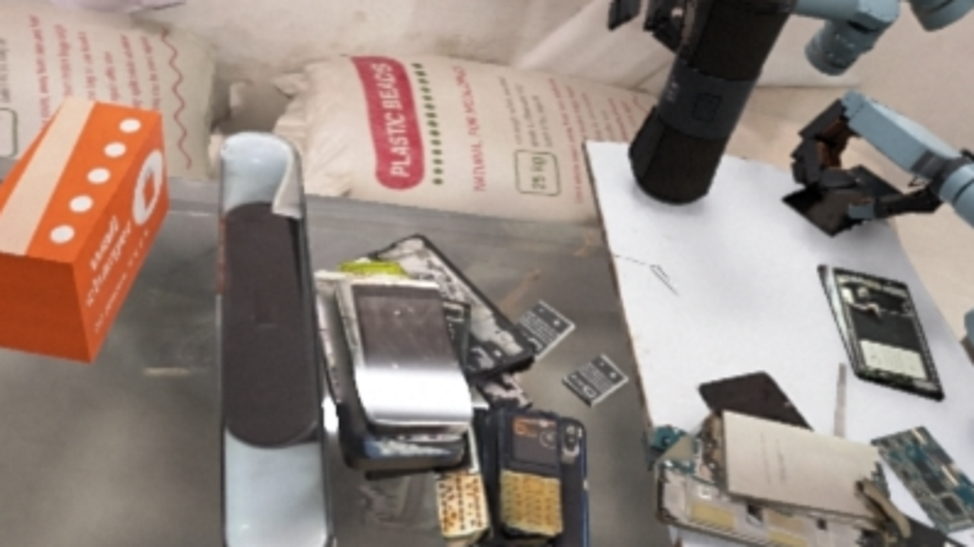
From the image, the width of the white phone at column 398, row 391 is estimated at 3 inches.
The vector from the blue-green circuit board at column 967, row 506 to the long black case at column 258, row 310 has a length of 23 inches.
